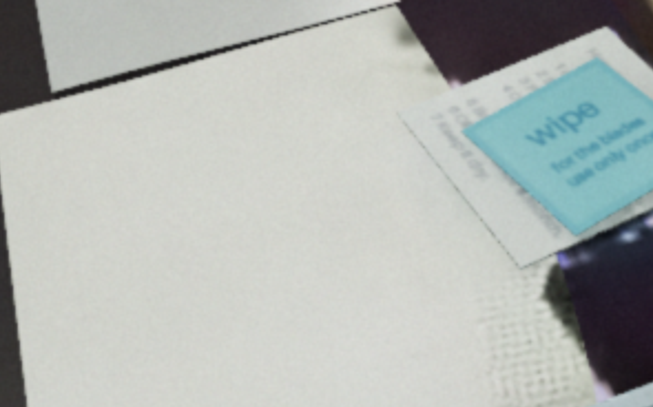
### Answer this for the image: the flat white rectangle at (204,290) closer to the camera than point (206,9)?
yes

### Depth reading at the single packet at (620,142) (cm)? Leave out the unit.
34.4

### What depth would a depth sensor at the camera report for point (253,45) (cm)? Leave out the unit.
39.7

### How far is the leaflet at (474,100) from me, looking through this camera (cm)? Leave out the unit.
36.5

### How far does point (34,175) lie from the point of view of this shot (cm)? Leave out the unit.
36.8

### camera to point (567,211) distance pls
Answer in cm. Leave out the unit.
33.0

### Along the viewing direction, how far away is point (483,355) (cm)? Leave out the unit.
30.6

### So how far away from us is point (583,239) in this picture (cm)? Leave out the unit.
32.6

